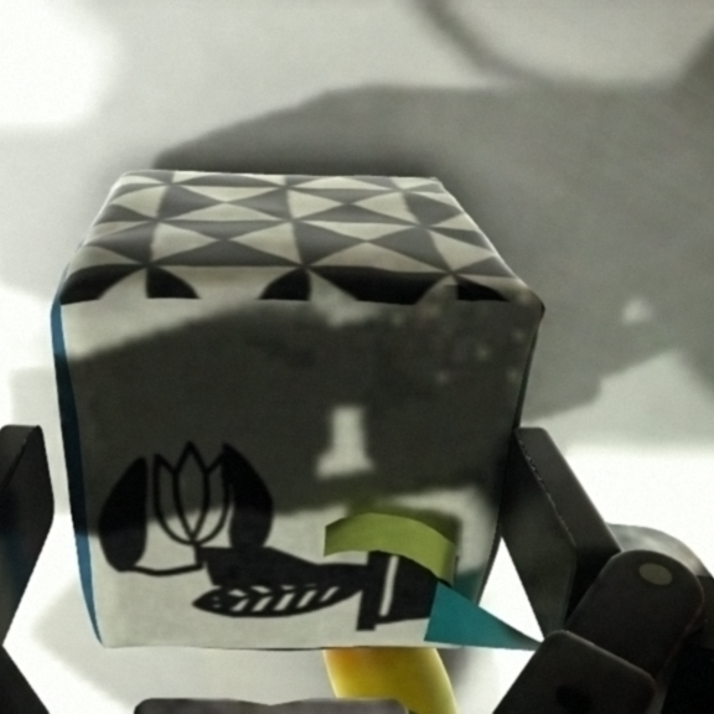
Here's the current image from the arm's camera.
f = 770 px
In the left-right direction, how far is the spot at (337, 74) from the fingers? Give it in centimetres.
1.5 centimetres right
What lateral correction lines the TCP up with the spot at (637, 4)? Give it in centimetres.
8.3 centimetres right
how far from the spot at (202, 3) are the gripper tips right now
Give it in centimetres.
10.0 centimetres
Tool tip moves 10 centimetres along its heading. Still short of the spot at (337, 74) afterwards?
no
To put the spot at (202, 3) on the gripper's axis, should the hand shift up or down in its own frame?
up
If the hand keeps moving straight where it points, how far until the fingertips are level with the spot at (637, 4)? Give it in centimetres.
6.1 centimetres
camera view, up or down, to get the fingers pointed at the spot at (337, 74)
up
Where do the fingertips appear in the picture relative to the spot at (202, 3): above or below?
below
